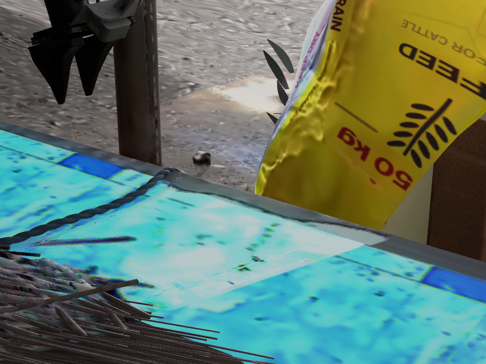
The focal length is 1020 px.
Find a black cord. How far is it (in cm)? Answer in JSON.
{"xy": [103, 208], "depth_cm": 71.2}
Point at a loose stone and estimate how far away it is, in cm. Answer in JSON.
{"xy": [199, 163], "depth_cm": 228.4}
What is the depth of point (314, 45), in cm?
161.9
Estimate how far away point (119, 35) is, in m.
1.302
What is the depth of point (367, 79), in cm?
154.5
